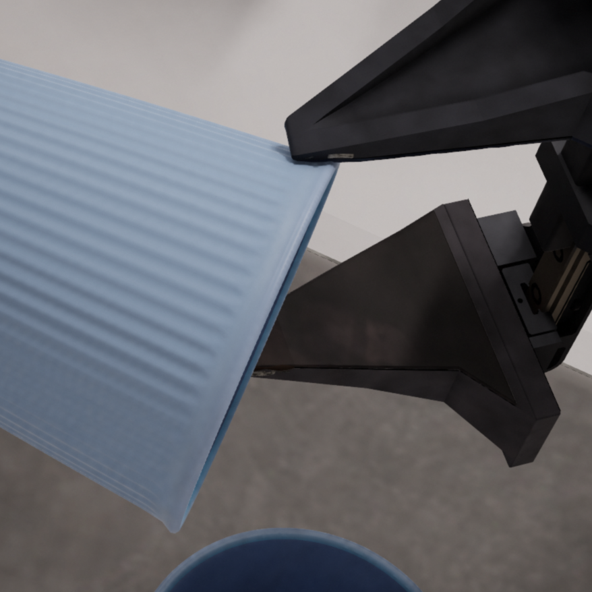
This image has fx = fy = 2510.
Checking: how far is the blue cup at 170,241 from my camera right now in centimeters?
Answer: 48.0
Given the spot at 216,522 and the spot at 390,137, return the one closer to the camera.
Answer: spot at 390,137
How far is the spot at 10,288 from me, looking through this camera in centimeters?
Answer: 48.2
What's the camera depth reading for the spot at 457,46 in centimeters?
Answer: 51.3
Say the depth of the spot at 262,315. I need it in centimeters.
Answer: 47.4
